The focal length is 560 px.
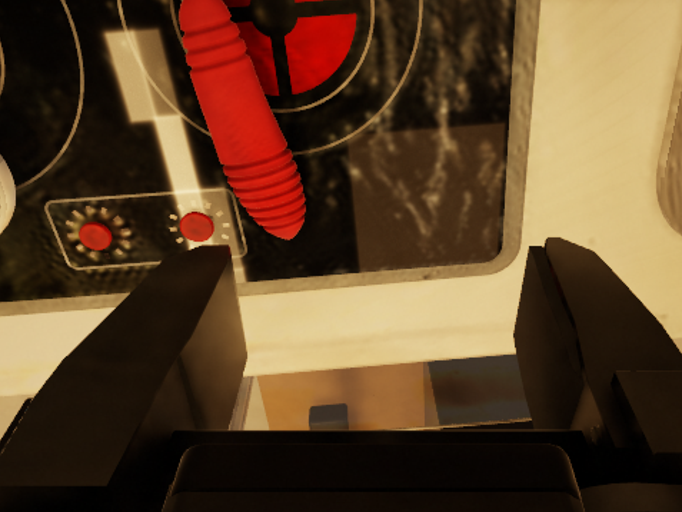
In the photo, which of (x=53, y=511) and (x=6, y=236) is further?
(x=6, y=236)

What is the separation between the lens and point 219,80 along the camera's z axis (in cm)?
16.4

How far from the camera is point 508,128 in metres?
0.189

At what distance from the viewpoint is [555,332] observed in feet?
0.270

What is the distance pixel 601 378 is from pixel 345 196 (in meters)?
0.140

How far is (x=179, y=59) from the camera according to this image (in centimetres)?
17.9

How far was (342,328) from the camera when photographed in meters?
0.240

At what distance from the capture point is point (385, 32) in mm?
174

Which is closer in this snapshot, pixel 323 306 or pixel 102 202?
pixel 102 202

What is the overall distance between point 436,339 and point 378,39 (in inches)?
5.06

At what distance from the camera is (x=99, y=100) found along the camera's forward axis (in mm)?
186

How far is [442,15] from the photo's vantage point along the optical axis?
0.171 metres

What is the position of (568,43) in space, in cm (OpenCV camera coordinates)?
(7.4, -6.9, 17.8)

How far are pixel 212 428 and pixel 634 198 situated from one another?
18.3cm

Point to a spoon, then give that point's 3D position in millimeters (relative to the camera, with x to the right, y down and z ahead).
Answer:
(223, 89), at (-34, -48, 165)

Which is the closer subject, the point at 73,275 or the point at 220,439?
the point at 220,439

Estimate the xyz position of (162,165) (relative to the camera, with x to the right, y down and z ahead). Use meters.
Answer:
(-0.061, -0.031, 0.197)

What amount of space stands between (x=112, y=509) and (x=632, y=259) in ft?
0.705
